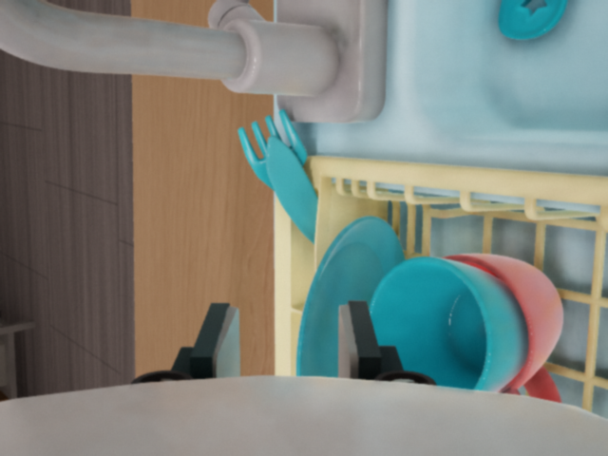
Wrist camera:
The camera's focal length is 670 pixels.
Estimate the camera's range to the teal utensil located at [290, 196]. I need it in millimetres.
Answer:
Approximately 290 mm.
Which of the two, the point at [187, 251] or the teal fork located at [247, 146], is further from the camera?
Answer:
The point at [187, 251].
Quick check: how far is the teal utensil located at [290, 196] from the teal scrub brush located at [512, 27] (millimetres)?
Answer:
Approximately 116 mm.
